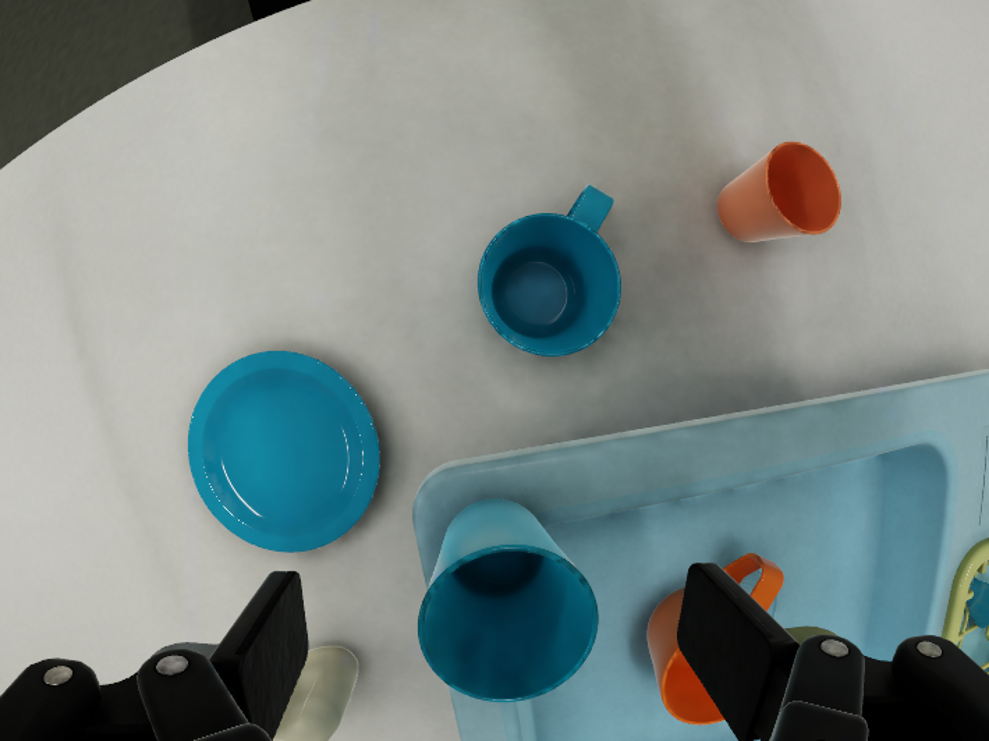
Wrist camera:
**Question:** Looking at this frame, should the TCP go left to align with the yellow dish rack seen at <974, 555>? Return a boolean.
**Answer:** false

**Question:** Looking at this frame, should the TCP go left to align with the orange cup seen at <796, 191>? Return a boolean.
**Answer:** false

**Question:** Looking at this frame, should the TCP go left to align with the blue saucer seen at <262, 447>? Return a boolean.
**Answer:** true

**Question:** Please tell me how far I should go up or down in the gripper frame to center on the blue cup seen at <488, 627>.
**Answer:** down: 2.4 cm

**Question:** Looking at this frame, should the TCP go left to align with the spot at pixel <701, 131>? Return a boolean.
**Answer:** false

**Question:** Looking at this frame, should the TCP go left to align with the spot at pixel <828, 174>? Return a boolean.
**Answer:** false

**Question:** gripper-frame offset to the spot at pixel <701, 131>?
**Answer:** right: 11.5 cm, then up: 16.7 cm, then forward: 13.5 cm

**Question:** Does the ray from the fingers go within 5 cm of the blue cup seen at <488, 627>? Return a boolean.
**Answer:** true

